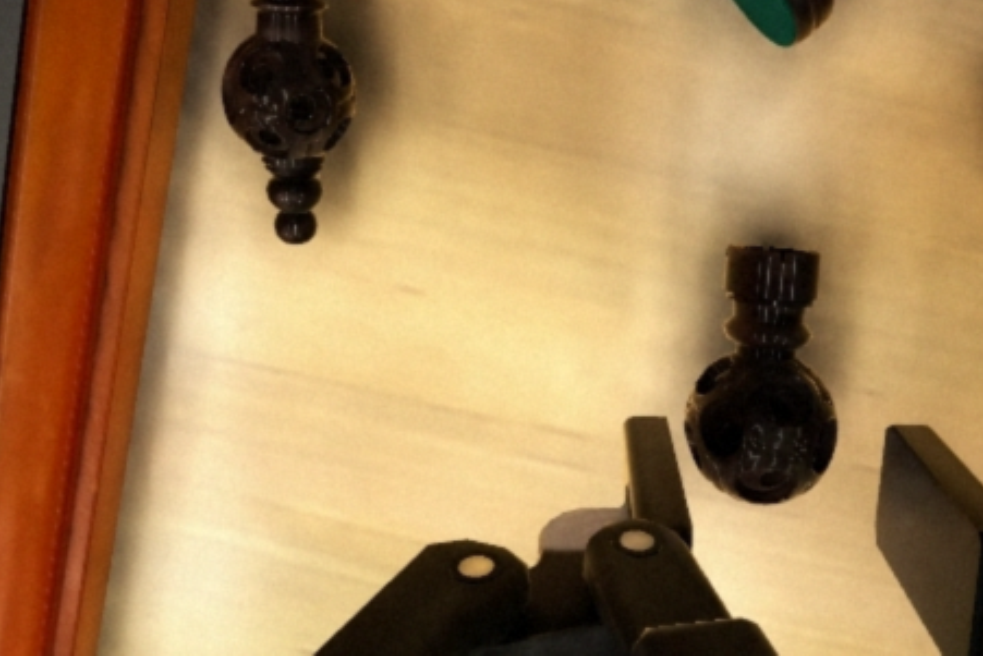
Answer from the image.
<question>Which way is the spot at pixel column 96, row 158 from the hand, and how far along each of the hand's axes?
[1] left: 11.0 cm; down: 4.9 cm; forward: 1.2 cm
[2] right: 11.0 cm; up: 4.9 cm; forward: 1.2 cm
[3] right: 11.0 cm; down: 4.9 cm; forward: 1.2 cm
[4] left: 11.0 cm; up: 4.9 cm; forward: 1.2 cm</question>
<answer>4</answer>
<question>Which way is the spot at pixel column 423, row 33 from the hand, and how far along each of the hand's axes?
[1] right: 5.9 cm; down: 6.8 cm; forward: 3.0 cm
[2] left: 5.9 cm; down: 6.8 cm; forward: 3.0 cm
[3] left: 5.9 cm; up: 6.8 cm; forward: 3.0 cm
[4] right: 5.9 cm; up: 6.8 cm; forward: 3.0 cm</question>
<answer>3</answer>
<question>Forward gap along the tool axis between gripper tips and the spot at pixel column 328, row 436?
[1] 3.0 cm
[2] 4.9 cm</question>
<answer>1</answer>
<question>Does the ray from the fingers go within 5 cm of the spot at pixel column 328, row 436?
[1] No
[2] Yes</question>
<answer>1</answer>
